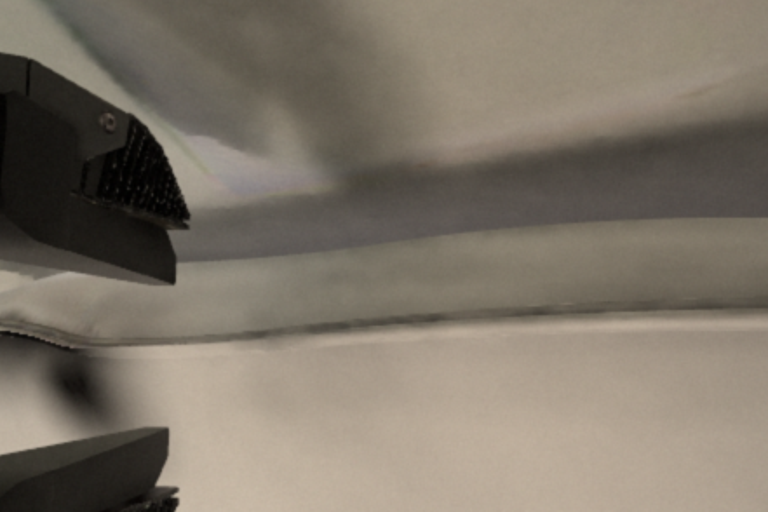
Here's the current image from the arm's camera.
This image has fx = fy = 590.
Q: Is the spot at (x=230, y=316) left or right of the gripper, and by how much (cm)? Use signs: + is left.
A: -1
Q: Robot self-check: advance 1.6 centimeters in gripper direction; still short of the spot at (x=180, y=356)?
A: yes
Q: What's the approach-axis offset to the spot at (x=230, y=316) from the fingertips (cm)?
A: 3
